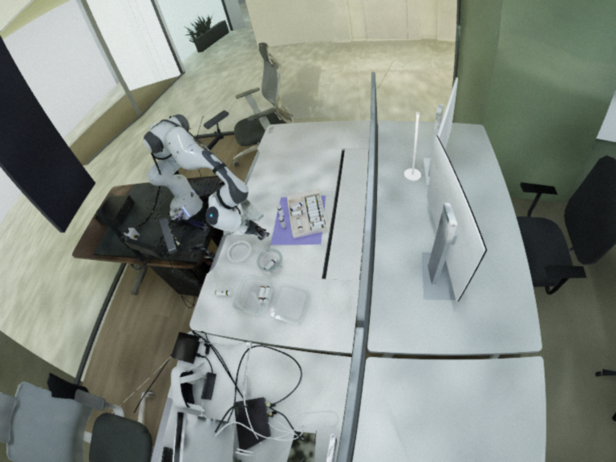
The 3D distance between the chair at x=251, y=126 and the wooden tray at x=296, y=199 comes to 1.5 m.
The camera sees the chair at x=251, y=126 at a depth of 2.9 m.
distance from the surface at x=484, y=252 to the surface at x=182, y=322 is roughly 2.1 m
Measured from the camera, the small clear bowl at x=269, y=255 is 1.5 m away.
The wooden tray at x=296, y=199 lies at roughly 1.7 m from the camera.
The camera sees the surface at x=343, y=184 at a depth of 1.7 m.
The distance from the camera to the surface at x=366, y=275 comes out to 0.9 m.
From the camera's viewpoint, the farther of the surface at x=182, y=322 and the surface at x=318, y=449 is the surface at x=182, y=322.
